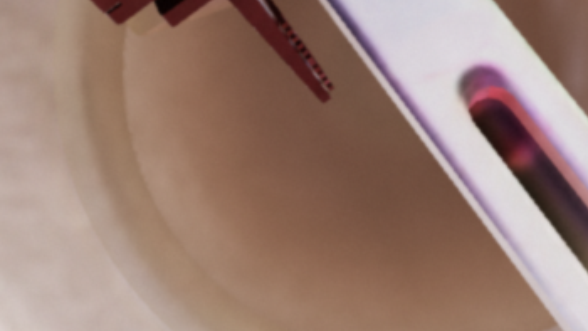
> The white utensil @ column 578, row 205 — depth?
Options: 640 millimetres | 142 millimetres | 302 millimetres
302 millimetres
> How far away does point column 402, row 103 sit from the point where this was shot?
Options: 618 millimetres | 436 millimetres | 875 millimetres | 308 millimetres
308 millimetres
> Point column 355, row 39 is how far from the camera?
Options: 72 millimetres | 316 millimetres | 151 millimetres | 34 millimetres
316 millimetres
> So how far is point column 83, row 288 from the white utensil @ column 578, row 205?
Options: 310 millimetres | 878 millimetres | 521 millimetres | 184 millimetres
184 millimetres
> Give me the depth of point column 407, row 96.
Options: 127 millimetres | 197 millimetres | 304 millimetres | 82 millimetres
304 millimetres
